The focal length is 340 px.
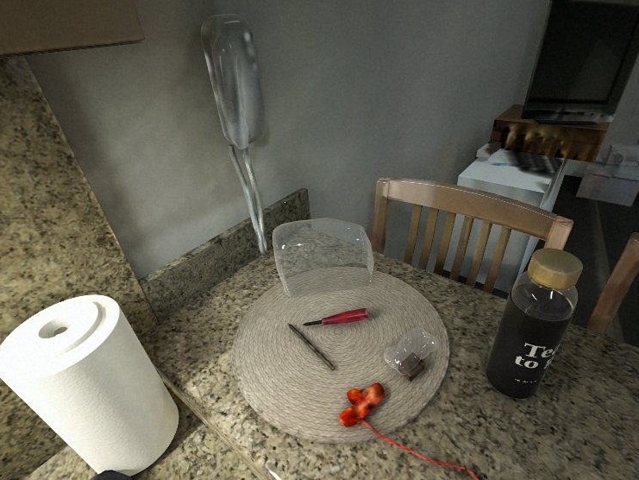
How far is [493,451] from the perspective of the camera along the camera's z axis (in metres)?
0.43

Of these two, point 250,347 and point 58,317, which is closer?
point 58,317

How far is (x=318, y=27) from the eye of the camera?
2.551 feet

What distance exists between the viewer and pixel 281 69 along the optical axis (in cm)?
73.3

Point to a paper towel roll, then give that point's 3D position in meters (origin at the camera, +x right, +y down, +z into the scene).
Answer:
[124,401], at (-0.275, 0.227, 0.477)

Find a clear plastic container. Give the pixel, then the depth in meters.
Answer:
[321,264], 0.654 meters

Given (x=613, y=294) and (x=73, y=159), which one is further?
(x=613, y=294)

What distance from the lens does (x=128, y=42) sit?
22.7 centimetres

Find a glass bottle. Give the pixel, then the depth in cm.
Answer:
[535,338], 41.1 cm

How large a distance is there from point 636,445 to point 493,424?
0.17m

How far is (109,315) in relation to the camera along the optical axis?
1.535ft

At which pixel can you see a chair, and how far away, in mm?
(462, 196), 843 mm

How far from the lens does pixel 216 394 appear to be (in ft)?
1.74

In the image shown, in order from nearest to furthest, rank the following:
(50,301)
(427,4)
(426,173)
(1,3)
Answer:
(1,3), (50,301), (427,4), (426,173)

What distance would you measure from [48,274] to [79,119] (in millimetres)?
231

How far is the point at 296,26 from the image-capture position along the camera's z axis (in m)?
0.73

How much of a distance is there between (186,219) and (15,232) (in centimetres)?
25.9

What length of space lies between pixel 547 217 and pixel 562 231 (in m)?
0.04

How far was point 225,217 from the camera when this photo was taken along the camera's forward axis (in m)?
0.74

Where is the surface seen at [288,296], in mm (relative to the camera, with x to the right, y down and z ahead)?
(-64, 117, 696)

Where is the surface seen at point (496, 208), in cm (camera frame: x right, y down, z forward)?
(42.4, -7.5, 79.9)
